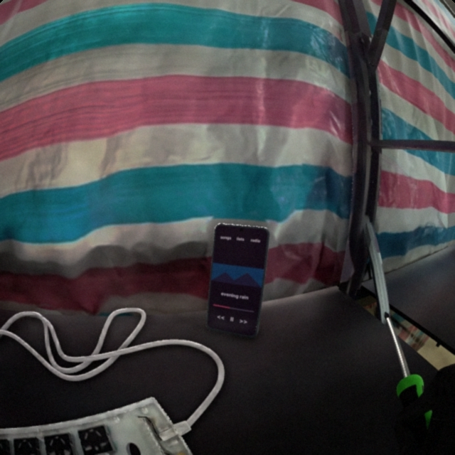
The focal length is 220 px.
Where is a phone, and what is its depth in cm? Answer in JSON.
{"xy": [239, 312], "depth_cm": 28.5}
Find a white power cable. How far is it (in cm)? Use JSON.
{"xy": [120, 351], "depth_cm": 22.7}
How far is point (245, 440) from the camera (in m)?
0.138
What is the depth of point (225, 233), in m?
0.296
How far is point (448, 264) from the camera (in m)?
0.434
